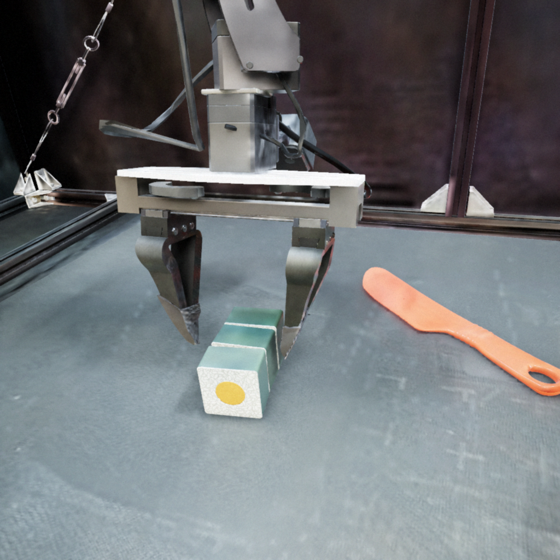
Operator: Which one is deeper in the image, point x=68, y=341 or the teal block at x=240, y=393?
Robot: I think point x=68, y=341.
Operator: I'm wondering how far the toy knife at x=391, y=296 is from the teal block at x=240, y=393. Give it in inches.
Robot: About 6.9 inches.
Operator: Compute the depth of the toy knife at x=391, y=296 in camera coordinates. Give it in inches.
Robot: I'd say 15.5 inches.
